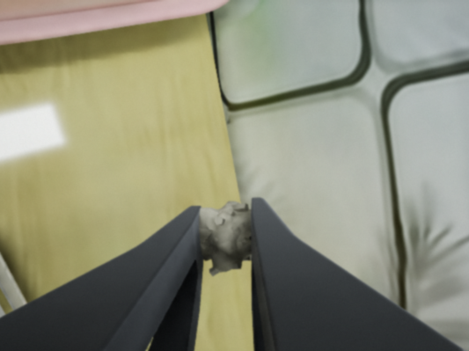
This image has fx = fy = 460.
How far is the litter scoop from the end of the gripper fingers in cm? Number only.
31.3
